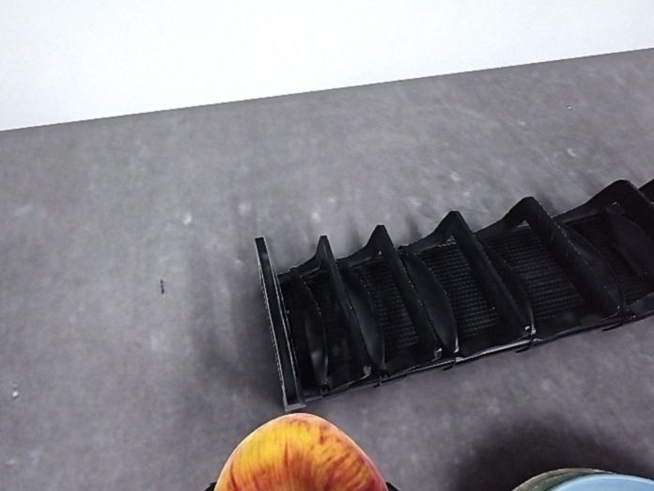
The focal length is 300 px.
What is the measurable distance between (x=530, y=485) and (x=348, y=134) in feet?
1.25

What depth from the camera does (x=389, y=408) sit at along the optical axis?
24.4cm

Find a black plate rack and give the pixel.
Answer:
(573, 290)

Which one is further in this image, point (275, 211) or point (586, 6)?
point (586, 6)

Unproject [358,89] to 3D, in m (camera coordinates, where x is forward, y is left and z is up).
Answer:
(0.472, -0.037, 0.225)

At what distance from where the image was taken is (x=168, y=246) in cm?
29.3

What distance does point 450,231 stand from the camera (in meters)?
0.27

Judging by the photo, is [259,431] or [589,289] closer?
[259,431]

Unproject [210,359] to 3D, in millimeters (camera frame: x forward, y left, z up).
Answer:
(241, 103, -100)

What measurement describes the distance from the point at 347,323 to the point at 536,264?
0.741 feet

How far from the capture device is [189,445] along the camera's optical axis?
0.675 ft

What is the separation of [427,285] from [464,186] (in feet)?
0.54

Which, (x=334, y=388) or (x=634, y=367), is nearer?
(x=334, y=388)

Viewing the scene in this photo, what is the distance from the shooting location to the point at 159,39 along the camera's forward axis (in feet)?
1.13

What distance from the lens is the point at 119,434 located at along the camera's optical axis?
201 mm

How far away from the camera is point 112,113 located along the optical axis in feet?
1.27

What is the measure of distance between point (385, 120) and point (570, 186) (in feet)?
0.76

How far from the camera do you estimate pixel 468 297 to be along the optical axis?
0.975 feet
